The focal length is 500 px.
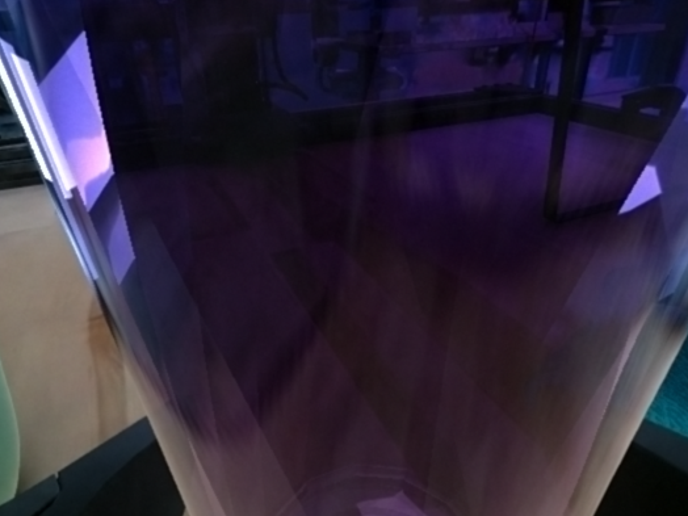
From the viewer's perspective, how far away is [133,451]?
0.074m

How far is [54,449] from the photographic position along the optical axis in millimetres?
171

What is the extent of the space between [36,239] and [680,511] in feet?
1.208

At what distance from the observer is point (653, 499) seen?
0.243 ft

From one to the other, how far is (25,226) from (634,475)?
392 millimetres

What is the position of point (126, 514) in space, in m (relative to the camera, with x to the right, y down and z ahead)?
(-0.032, 0.037, 0.070)

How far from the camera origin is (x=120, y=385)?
20.0 centimetres

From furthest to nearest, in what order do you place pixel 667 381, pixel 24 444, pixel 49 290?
pixel 49 290, pixel 667 381, pixel 24 444

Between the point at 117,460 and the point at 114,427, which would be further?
the point at 114,427

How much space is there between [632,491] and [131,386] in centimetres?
18.0

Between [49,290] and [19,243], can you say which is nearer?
[49,290]

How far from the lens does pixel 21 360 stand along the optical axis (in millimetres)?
215

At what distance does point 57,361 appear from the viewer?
0.214 metres

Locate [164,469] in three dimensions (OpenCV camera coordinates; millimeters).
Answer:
(-30, 36, 82)

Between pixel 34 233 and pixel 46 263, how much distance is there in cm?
5.7

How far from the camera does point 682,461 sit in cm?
7.2

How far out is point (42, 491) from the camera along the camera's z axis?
6.4 centimetres

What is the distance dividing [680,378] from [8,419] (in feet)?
0.769

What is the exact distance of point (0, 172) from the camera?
1.353ft

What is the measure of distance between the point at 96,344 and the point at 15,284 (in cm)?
9.3

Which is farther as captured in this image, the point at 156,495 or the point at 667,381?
the point at 667,381

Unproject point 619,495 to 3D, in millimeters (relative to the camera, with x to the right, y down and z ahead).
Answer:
(44, 38, 81)

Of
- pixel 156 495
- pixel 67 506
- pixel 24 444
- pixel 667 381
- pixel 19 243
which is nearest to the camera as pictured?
pixel 67 506
